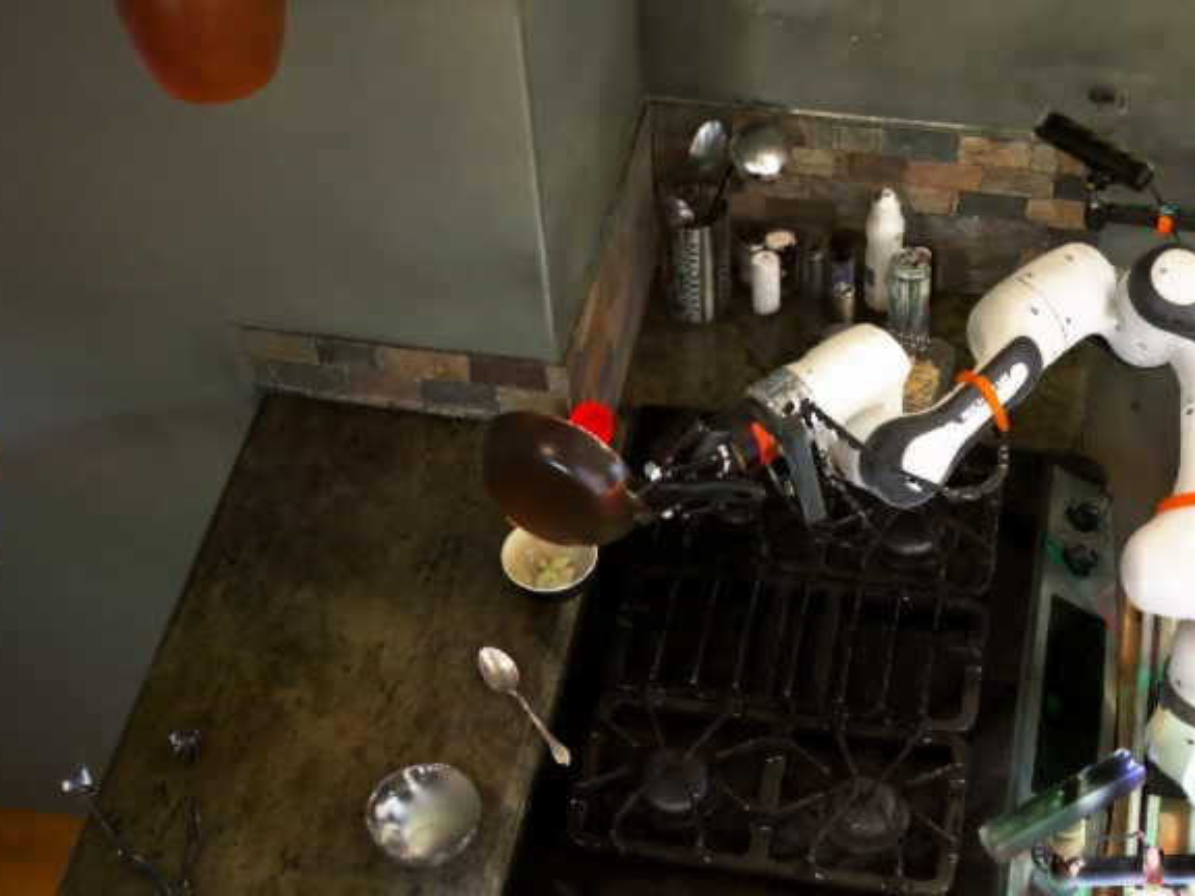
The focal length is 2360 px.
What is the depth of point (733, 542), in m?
3.08
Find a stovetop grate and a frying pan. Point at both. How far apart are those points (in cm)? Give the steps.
Stovetop grate: at (841, 724), depth ~ 283.6 cm
Frying pan: at (534, 484), depth ~ 259.4 cm
Offset in the image plane ~ 45.3 cm
Depth offset = 283.6 - 259.4 = 24.2 cm
Total distance = sqrt(offset in the image plane**2 + depth offset**2) = sqrt(45.3**2 + 24.2**2) = 51.4 cm
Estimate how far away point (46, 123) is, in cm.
275.1
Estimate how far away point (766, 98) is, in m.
3.22
